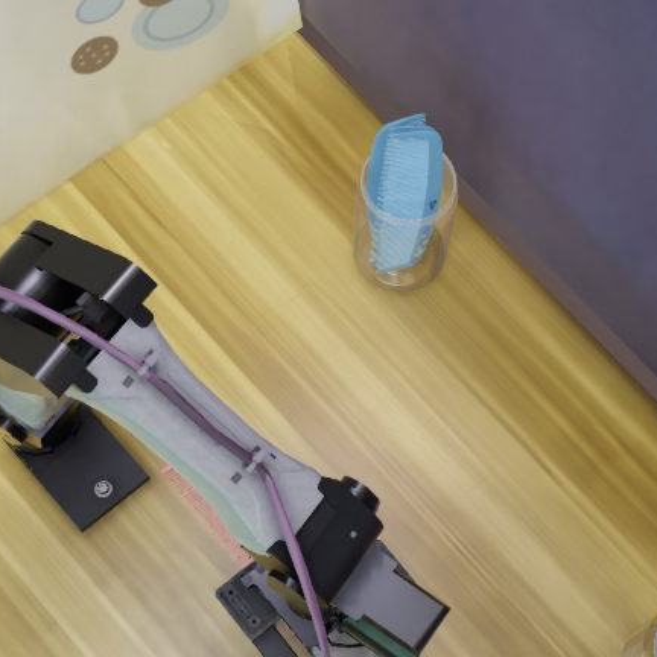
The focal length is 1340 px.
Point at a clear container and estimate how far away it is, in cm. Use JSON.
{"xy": [400, 251], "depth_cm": 120.4}
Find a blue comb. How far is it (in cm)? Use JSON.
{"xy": [426, 181], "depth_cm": 120.7}
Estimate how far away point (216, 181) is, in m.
1.315
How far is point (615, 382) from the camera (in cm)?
129.7
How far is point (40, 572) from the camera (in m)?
1.155
